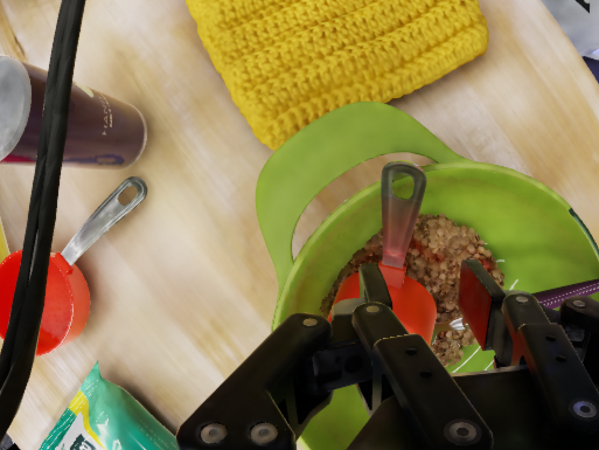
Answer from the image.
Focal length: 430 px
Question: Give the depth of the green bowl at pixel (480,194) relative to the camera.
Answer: around 22.6 centimetres

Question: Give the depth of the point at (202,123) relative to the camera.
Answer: around 27.6 centimetres

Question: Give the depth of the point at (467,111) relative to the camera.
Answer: around 26.4 centimetres

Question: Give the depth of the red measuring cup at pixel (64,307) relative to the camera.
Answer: around 28.2 centimetres

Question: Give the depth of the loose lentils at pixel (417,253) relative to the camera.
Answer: around 25.5 centimetres

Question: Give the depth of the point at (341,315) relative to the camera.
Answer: around 12.9 centimetres

